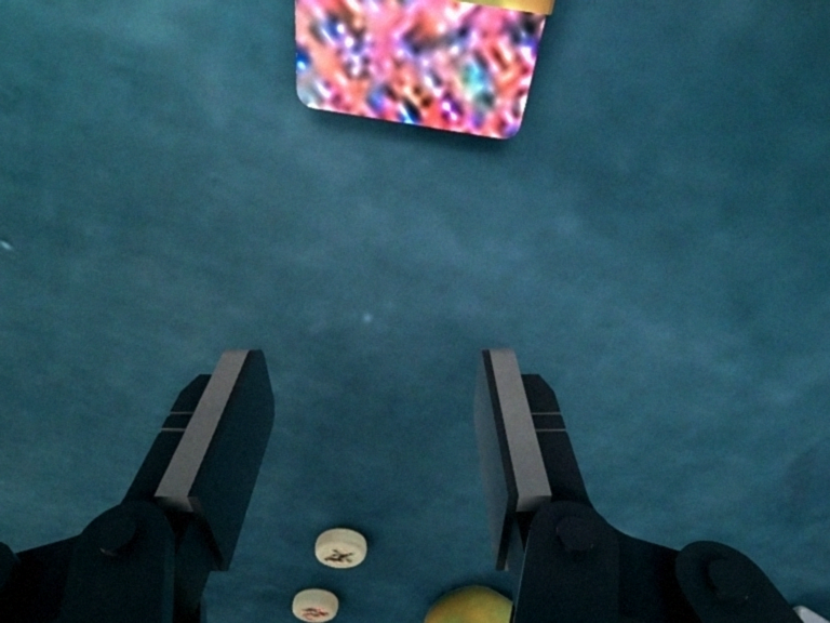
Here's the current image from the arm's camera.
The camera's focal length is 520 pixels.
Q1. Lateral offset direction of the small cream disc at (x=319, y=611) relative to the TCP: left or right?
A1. The small cream disc at (x=319, y=611)? left.

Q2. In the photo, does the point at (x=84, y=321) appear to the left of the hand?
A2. Yes

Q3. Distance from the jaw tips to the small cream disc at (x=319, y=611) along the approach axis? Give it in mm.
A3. Around 62 mm forward.

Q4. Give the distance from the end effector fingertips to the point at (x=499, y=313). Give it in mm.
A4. The gap is 86 mm.

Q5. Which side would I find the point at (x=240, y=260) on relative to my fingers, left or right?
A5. I'd say left.

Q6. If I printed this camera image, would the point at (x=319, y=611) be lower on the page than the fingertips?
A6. Yes.

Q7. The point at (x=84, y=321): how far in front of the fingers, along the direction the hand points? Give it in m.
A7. 0.070 m forward.

